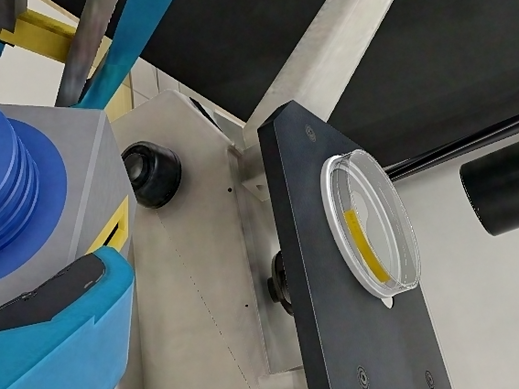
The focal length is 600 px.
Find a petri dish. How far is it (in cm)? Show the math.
Location: (357, 188)
Endpoints: (344, 154), (403, 291)
Size in pixels = sqrt((403 - 344)^2 + (291 - 154)^2) = 149 px
Physical size ≈ 9.0 cm
Depth = focal length * physical size / size in pixels = 600 * 9.0 / 149 = 36.2 cm
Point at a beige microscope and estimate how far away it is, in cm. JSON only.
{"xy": [235, 201], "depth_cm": 40.6}
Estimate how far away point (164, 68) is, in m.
0.79
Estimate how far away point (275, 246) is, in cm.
46.1
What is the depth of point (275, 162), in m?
0.34
